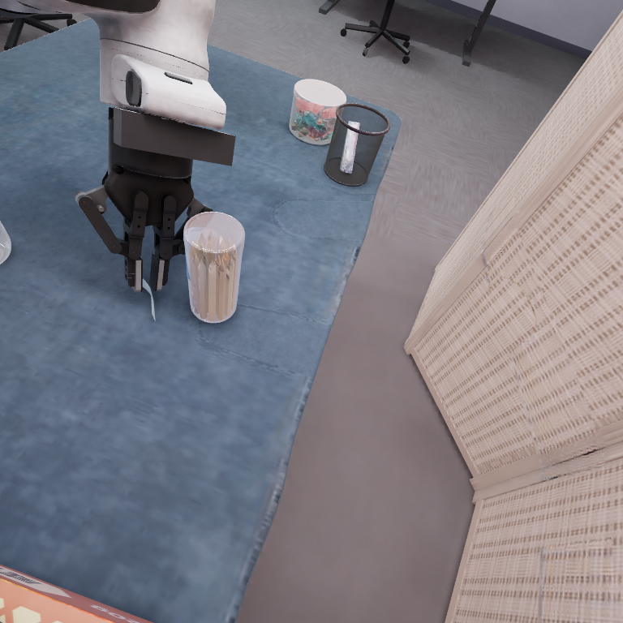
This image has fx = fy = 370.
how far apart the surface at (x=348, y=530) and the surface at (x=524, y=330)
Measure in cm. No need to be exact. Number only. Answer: 69
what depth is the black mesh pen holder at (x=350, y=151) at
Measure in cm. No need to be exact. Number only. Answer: 59
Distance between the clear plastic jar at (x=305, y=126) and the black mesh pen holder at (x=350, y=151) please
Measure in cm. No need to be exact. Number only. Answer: 13
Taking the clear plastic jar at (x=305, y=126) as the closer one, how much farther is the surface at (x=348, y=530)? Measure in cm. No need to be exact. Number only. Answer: 33
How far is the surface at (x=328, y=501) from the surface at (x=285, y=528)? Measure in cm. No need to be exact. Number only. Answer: 13
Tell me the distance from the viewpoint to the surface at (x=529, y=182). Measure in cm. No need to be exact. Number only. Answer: 91
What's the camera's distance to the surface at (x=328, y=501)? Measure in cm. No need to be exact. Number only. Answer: 103
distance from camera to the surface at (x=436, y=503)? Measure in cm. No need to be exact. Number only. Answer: 109
